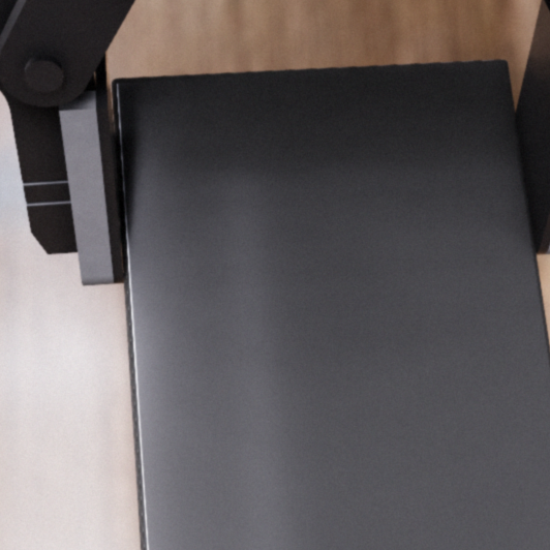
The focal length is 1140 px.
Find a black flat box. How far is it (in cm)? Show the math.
Position in the image: (267, 350)
Edge pixels: (128, 351), (546, 325)
Span in pixels = √((546 − 128)² + (351 − 325)²) = 419 px
Physical span ≈ 6.7 cm
Distance = focal length × physical span / span in pixels = 1140 × 6.7 / 419 = 18.2 cm
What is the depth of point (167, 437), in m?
0.175
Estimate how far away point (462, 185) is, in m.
0.188
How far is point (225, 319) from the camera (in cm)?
18.0
